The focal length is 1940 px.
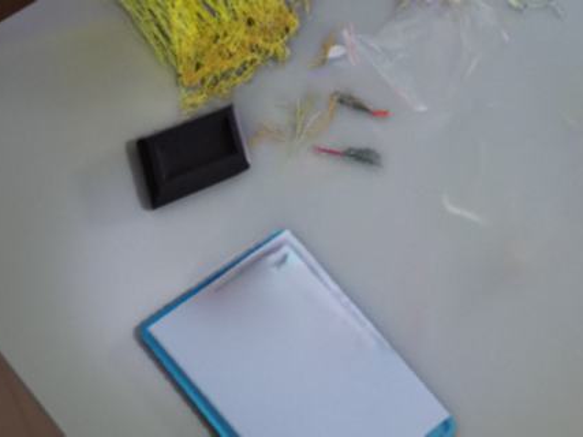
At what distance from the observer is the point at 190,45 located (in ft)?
8.268

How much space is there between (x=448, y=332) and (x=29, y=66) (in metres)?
0.632

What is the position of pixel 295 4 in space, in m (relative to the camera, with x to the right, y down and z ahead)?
(0.005, -0.284, 2.572)

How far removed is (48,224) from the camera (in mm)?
2385

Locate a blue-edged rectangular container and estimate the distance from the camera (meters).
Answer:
(190, 387), 2.320 meters

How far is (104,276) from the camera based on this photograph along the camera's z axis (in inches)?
93.17

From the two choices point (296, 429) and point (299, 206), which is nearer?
point (296, 429)

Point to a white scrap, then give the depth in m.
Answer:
(339, 49), 2.556 m

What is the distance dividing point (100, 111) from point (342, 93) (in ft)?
1.043

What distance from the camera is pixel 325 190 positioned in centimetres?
246.7

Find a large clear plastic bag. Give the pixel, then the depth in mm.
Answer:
[449, 41], 2565 mm

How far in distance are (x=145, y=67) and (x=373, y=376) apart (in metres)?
0.509

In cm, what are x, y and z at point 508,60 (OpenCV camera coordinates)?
(29.1, -21.1, 259.6)

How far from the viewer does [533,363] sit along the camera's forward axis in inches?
94.79

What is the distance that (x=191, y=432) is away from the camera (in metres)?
2.298

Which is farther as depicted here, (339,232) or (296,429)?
(339,232)

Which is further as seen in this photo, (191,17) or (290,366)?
(191,17)

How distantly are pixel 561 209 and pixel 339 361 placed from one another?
38.7 cm

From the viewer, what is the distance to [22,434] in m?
3.024

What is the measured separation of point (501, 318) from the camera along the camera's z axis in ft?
7.965
